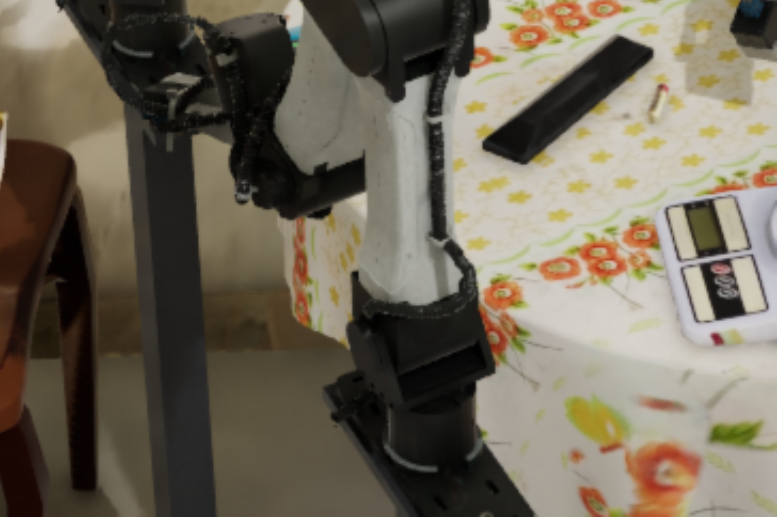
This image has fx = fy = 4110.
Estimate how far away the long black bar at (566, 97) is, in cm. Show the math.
True span ≈ 3.6 cm
Opposite edges: (554, 83), (582, 117)
Span in pixels = √((582 - 554)² + (117 - 83)²) = 44 px
Distance = focal length × true span / span in pixels = 4110 × 3.6 / 44 = 336.3 cm
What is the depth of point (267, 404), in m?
4.009
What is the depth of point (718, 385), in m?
2.985
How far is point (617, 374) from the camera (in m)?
3.013
